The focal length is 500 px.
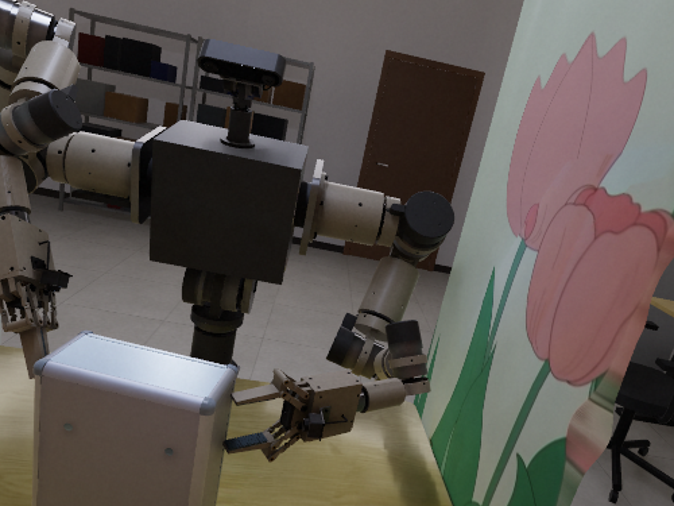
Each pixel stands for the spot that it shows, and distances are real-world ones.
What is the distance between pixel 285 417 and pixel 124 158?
641 millimetres

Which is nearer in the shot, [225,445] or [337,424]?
[225,445]

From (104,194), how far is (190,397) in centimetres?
66.3

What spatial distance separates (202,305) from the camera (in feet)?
3.993

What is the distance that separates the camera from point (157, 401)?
561 millimetres

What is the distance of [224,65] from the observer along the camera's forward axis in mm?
915

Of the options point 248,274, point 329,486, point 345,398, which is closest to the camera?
point 345,398

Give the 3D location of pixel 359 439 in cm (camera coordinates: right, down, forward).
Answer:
(4.6, 38.5, 102.6)

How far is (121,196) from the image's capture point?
105.9 cm

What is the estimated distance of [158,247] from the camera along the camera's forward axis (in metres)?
1.055

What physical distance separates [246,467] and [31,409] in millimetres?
410

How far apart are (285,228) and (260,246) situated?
6.6cm

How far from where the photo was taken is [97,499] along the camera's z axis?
0.609 metres

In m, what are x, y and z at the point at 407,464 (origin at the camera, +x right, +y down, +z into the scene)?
(0.140, 0.418, 0.976)

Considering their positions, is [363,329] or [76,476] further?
[363,329]

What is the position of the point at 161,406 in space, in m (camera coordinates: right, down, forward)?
(-0.197, 0.173, 0.563)

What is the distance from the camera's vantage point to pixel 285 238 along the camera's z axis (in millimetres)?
1036

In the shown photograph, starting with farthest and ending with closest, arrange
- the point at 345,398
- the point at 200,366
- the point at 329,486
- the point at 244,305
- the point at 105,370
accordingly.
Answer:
the point at 244,305, the point at 329,486, the point at 345,398, the point at 200,366, the point at 105,370

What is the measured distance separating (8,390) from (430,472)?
82.5 centimetres

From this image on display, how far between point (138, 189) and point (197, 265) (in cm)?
19.3

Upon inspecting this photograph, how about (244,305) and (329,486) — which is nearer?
(329,486)

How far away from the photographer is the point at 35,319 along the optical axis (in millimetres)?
612

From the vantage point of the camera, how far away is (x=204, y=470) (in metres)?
0.586
